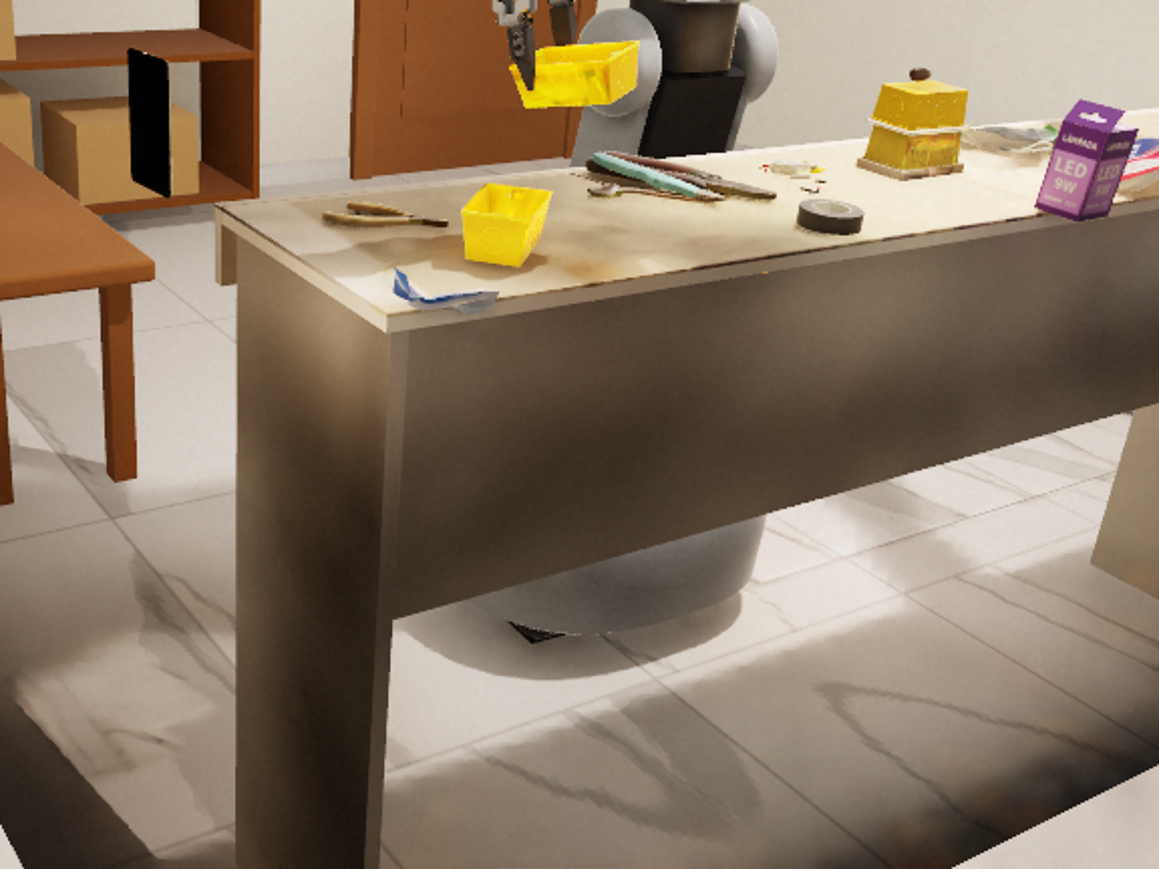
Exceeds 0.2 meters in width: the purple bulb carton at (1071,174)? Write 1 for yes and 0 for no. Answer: 0
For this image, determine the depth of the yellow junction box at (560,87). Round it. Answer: Around 1.3 meters.
